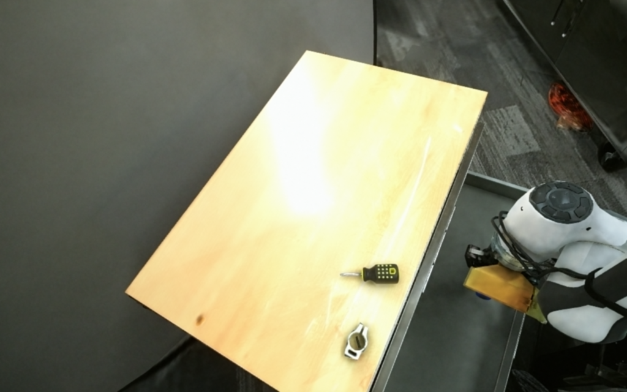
the yellow black screwdriver at <386, 274> z distance from camera = 57cm.
the drawer at <430, 250> z distance from camera = 67cm.
the spot at pixel <267, 116> z distance from camera = 83cm.
the spot at pixel <155, 192> z distance from camera = 102cm.
the silver round clamp at <352, 356> z distance from camera = 53cm.
the spot at pixel <157, 157> z distance from camera = 97cm.
the spot at pixel <625, 105> camera depth = 137cm.
which nearer the spot at pixel <498, 73> vs the spot at pixel <98, 125> = The spot at pixel <98, 125>.
